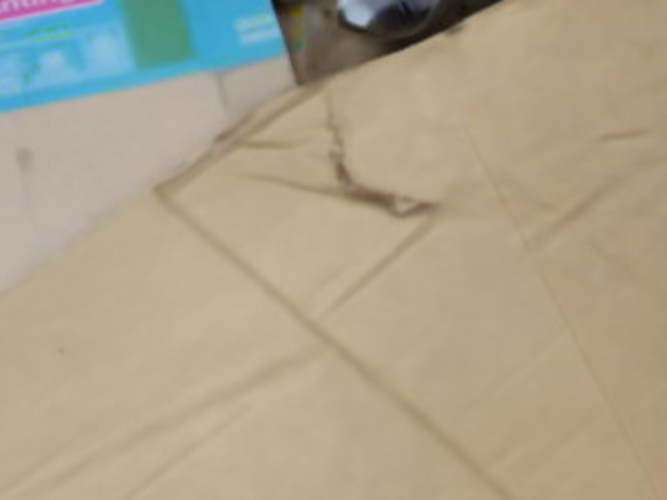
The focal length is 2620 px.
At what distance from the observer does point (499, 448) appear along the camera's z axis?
136.3cm

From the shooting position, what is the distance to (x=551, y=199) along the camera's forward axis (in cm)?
145.0

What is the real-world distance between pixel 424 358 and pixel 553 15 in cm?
25.4

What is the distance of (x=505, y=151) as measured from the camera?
1.47m

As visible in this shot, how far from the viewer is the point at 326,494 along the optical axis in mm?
1353

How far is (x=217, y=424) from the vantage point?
138.1 centimetres

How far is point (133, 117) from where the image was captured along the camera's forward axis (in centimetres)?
152.2

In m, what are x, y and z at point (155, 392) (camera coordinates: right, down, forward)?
(-0.095, 0.076, 1.396)

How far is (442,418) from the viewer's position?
1.38 metres

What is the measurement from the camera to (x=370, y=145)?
4.858 ft

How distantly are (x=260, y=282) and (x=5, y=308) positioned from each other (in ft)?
0.46

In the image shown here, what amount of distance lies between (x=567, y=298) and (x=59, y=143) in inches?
12.32

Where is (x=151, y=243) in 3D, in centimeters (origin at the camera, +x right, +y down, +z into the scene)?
(-10.1, -0.3, 145.3)

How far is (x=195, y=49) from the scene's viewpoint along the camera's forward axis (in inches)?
61.07

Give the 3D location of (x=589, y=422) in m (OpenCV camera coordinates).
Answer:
(0.132, 0.089, 1.367)

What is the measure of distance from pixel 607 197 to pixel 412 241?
0.11 meters
